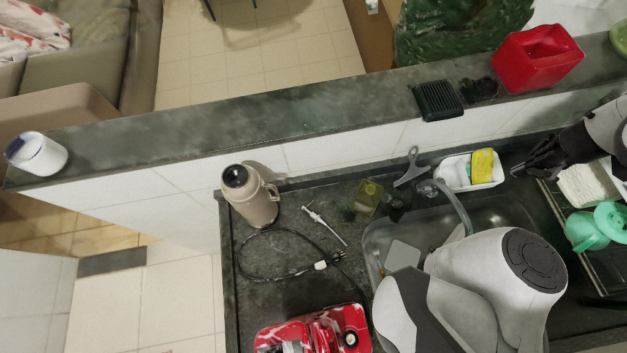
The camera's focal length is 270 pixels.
Is the olive green bottle @ (363, 203) more distant from the camera than 180 cm?
(A) Yes
(B) No
(B)
Compute the norm of the vector from the red container @ (524, 63) to the beige thermos flask @ (248, 204).
(A) 201.7 cm
(B) 39.7 cm
(C) 117.3 cm
(D) 68.2 cm
(D)
What's the straight distance from the grey stone ledge @ (225, 132) over to the white cup @ (48, 162)?
(A) 23.6 cm
(B) 37.9 cm
(C) 98.0 cm
(D) 60.9 cm
(B)
